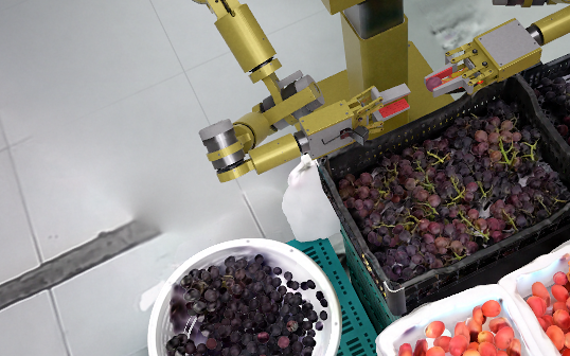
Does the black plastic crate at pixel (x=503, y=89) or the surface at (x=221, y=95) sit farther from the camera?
The surface at (x=221, y=95)
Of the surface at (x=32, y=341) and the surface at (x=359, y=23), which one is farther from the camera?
The surface at (x=32, y=341)
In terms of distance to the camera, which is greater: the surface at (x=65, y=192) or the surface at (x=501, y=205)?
The surface at (x=65, y=192)
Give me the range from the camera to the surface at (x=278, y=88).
5.3 ft
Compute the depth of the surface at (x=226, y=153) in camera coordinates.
4.4 ft
